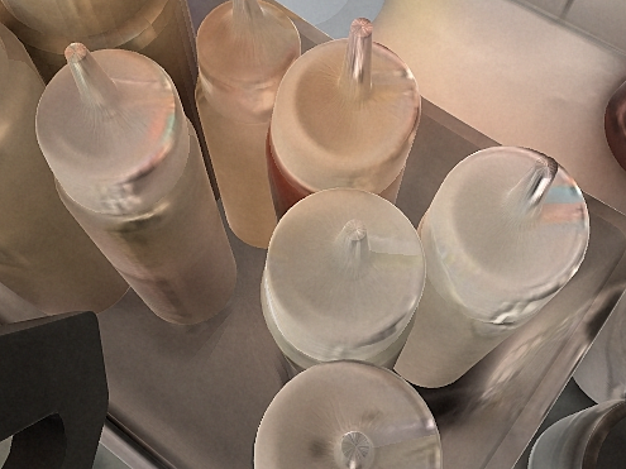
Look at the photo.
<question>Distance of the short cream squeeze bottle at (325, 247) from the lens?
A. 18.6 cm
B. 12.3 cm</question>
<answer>A.</answer>
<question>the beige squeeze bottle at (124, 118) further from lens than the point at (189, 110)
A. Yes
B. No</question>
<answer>B.</answer>
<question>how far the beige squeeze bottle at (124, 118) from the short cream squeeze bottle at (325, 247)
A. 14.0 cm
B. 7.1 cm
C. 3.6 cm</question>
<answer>B.</answer>
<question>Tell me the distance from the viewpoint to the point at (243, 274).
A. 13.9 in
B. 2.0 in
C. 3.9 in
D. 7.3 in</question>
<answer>A.</answer>
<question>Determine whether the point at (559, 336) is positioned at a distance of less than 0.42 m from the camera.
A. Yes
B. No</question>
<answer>A.</answer>
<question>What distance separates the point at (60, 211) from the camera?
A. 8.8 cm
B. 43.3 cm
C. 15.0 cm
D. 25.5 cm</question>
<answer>D.</answer>
